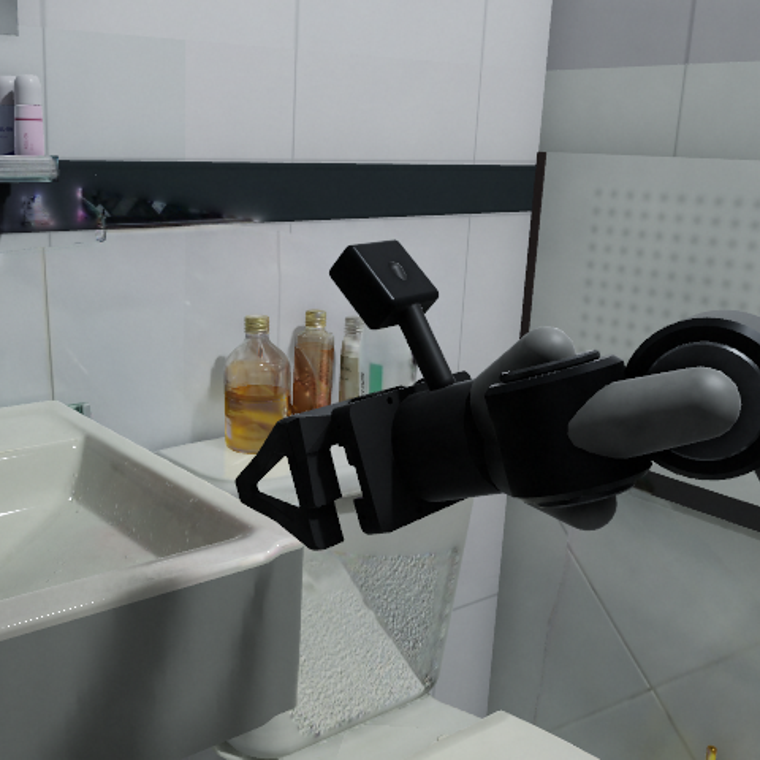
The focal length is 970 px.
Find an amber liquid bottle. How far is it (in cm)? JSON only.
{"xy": [246, 415], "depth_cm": 106.8}
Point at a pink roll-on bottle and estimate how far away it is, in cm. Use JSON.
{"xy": [29, 119], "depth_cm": 87.6}
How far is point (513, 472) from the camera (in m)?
0.398
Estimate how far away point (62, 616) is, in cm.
55.9
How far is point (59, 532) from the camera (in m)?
0.805
